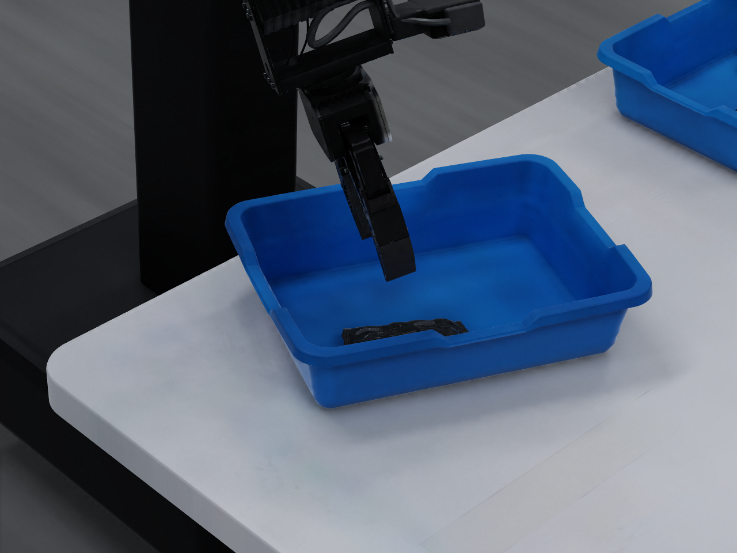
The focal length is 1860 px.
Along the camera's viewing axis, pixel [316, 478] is 148 cm out.
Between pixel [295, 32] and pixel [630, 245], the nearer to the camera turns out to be pixel [630, 245].
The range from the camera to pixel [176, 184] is 236 cm.
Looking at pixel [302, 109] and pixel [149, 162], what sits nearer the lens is pixel [149, 162].
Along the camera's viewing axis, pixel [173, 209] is 239 cm out.
